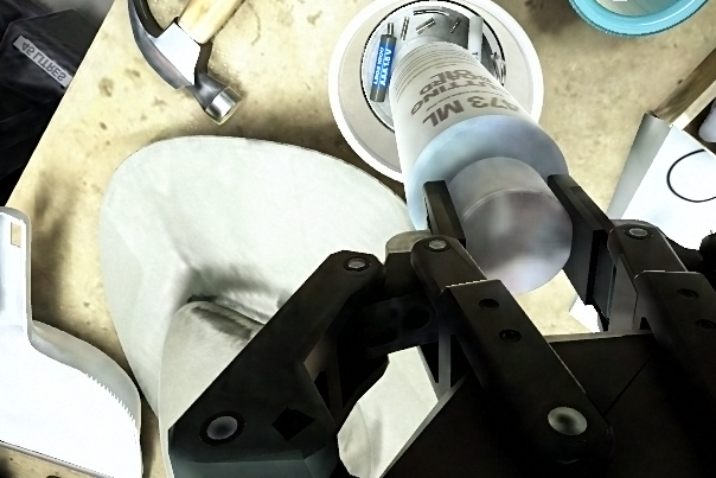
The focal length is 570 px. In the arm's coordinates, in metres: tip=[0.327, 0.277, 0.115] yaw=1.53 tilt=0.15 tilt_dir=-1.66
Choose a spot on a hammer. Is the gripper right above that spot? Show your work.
Hammer: pixel (184, 42)
Where the gripper would land: (475, 91)
Error right in the picture ≈ -0.186 m
Error up in the picture ≈ 0.020 m
Picture right, in the arm's axes = (cos(yaw), sin(yaw)) = (cos(1.53), sin(1.53)) = (0.041, 0.999)
Picture up, in the arm's axes = (-sin(yaw), cos(yaw)) = (-0.999, 0.041)
Move = error right · picture right + error up · picture up = -0.186 · (0.041, 0.999) + 0.020 · (-0.999, 0.041) = (-0.028, -0.185) m
Target = tip + move = (0.327, 0.277) + (-0.028, -0.185) = (0.299, 0.092) m
Length of the move = √((-0.028)² + (-0.185)²) = 0.187 m
Lined up (within 0.02 m)? 0.187 ≥ 0.02, so no
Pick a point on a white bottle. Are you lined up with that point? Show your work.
White bottle: pixel (451, 127)
Where the gripper would land: (475, 91)
Error right in the picture ≈ -0.013 m
Error up in the picture ≈ 0.022 m (measured parallel to the ground, though from here the point appears below the landing spot)
Picture right, in the arm's axes = (cos(yaw), sin(yaw)) = (cos(1.53), sin(1.53)) = (0.041, 0.999)
Picture up, in the arm's axes = (-sin(yaw), cos(yaw)) = (-0.999, 0.041)
Move = error right · picture right + error up · picture up = -0.013 · (0.041, 0.999) + 0.022 · (-0.999, 0.041) = (-0.023, -0.012) m
Target = tip + move = (0.327, 0.277) + (-0.023, -0.012) = (0.304, 0.265) m
Length of the move = √((-0.023)² + (-0.012)²) = 0.026 m
Lined up (within 0.02 m)? 0.026 ≥ 0.02, so no
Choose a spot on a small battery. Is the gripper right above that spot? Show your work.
Small battery: pixel (383, 72)
Where the gripper would land: (475, 91)
Error right in the picture ≈ -0.057 m
Error up in the picture ≈ -0.003 m
Picture right, in the arm's axes = (cos(yaw), sin(yaw)) = (cos(1.53), sin(1.53)) = (0.041, 0.999)
Picture up, in the arm's axes = (-sin(yaw), cos(yaw)) = (-0.999, 0.041)
Move = error right · picture right + error up · picture up = -0.057 · (0.041, 0.999) + (-0.003) · (-0.999, 0.041) = (0.001, -0.057) m
Target = tip + move = (0.327, 0.277) + (0.001, -0.057) = (0.328, 0.220) m
Length of the move = √(0.001² + (-0.057)²) = 0.057 m
Lined up (within 0.02 m)? 0.057 ≥ 0.02, so no
